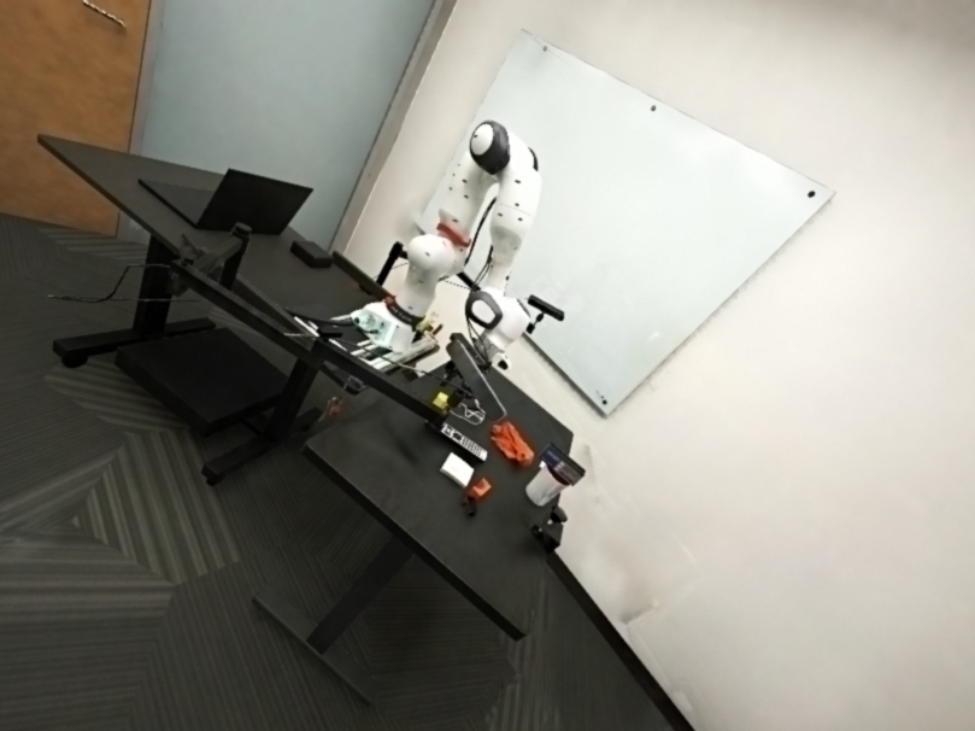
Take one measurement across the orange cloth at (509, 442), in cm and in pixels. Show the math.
True span ≈ 17.9 cm
Endpoints: (495, 424), (528, 466)
Apparent span = √((528 − 495)² + (466 − 424)²) = 53 px
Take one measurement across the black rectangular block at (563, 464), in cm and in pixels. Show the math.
True span ≈ 13.3 cm
Endpoints: (544, 448), (580, 479)
Apparent span = √((580 − 544)² + (479 − 448)²) = 48 px
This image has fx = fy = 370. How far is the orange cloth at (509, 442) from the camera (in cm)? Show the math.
Distance = focal length × true span ÷ apparent span = 370 × 17.9 ÷ 53 = 125.0 cm
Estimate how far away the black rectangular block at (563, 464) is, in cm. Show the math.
Distance = focal length × true span ÷ apparent span = 370 × 13.3 ÷ 48 = 102.5 cm
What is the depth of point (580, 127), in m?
1.893
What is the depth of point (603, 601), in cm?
196.2
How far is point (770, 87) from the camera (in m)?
1.481
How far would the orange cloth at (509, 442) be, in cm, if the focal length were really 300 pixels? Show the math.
Distance = focal length × true span ÷ apparent span = 300 × 17.9 ÷ 53 = 101.3 cm
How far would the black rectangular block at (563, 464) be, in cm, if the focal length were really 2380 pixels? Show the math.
Distance = focal length × true span ÷ apparent span = 2380 × 13.3 ÷ 48 = 659.5 cm
